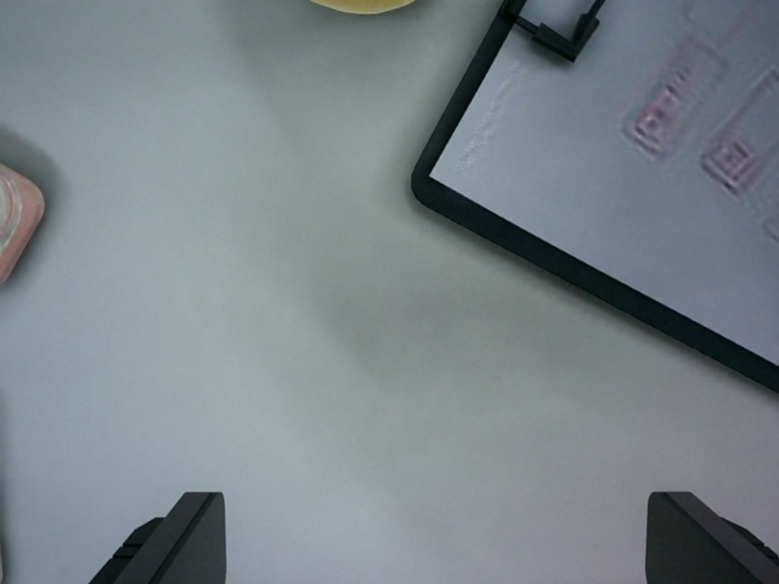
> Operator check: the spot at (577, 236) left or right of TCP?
For the spot at (577, 236), it's right.
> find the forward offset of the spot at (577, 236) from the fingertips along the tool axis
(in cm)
9.4 cm.
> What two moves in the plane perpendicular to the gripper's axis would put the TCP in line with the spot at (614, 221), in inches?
The alignment correction needed for the spot at (614, 221) in the gripper's frame is 2.7 in to the right and 2.6 in up.
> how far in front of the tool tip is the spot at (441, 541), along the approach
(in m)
That'd be 0.100 m.
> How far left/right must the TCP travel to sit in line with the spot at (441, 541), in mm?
Estimate: 10 mm to the right.
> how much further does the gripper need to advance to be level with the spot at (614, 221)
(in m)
About 0.094 m, forward only.
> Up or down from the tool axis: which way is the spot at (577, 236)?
In the tool frame, the vertical direction toward the spot at (577, 236) is up.
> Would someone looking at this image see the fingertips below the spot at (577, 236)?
Yes.
